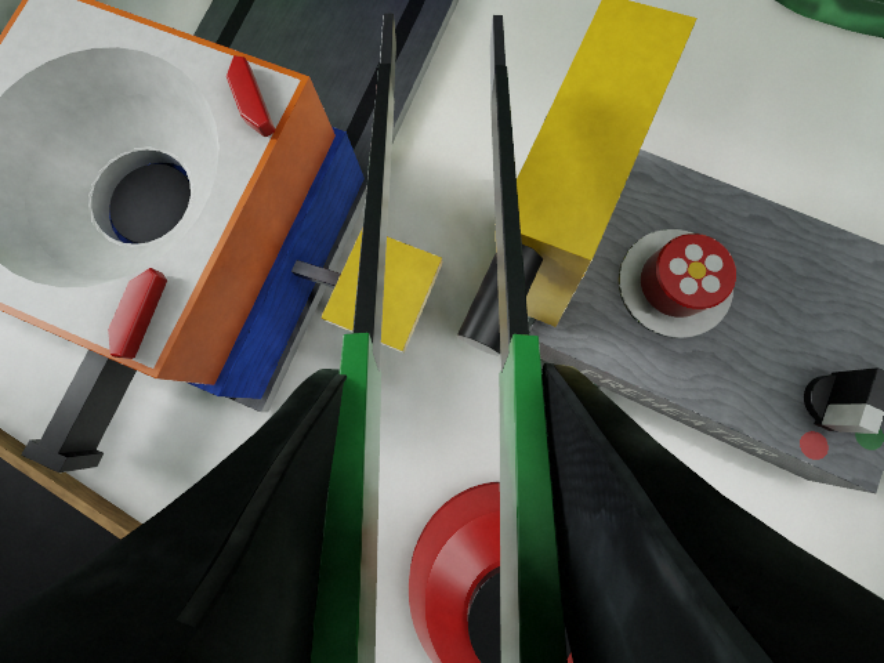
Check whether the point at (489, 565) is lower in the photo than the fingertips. Yes.
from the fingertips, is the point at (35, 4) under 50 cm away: yes
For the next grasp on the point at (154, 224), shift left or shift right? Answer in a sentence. Compared with the jaws, the point at (154, 224) is off to the left.
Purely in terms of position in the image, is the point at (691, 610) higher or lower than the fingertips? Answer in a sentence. In the image, the point at (691, 610) appears lower than the fingertips.
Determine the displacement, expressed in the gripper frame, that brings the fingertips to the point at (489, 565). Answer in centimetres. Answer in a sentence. For the tool tip to get to the point at (489, 565), move it 2.2 cm to the right, 14.2 cm down and 6.4 cm forward.
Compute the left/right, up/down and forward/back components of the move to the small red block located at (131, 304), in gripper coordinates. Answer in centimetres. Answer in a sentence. Using the gripper's own axes, the move from the fingertips to the small red block located at (131, 304) is 11.4 cm to the left, 2.0 cm down and 8.5 cm forward.
